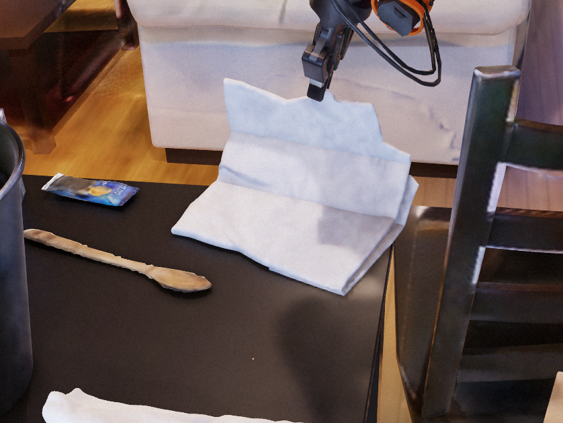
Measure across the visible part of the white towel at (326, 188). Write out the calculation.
Real size ≈ 28.2 cm
Edge pixels: (223, 152), (407, 217)
Size in the image = sqrt((407 - 223)^2 + (217 - 152)^2) = 195 px
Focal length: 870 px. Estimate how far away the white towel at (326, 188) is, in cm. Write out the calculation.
Distance from the camera = focal length * real size / size in the image = 870 * 28.2 / 195 = 125.8 cm
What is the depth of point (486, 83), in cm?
83.5
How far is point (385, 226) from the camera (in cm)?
112.1
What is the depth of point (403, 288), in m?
1.530
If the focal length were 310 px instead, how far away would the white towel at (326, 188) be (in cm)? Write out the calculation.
Distance from the camera = focal length * real size / size in the image = 310 * 28.2 / 195 = 44.8 cm
